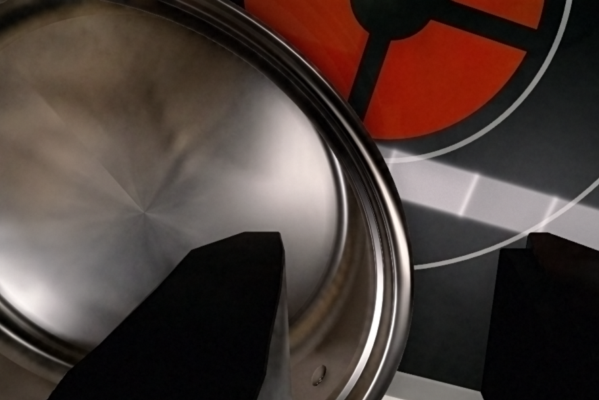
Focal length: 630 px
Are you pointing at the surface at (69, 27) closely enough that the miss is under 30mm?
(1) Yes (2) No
(2) No
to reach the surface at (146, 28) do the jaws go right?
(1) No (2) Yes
(1) No
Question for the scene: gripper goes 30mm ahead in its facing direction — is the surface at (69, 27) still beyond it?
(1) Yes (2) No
(1) Yes
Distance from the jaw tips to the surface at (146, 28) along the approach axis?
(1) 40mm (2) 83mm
(1) 40mm
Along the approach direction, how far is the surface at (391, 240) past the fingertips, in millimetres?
9mm.
